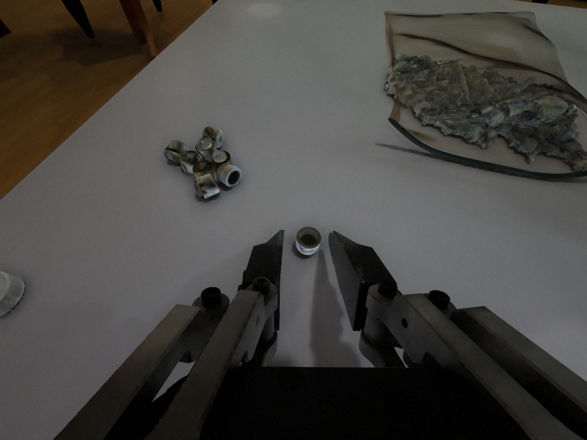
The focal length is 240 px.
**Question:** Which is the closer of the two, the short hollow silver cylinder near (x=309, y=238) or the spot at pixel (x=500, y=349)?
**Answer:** The spot at pixel (x=500, y=349).

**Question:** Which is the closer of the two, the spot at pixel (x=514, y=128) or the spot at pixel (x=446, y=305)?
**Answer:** The spot at pixel (x=446, y=305).

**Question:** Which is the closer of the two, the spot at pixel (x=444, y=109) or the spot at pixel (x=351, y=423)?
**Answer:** The spot at pixel (x=351, y=423).

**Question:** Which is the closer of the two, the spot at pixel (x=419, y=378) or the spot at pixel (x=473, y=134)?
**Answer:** The spot at pixel (x=419, y=378).

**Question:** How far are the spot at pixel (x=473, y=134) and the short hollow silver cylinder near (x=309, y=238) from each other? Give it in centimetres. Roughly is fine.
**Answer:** 17cm.

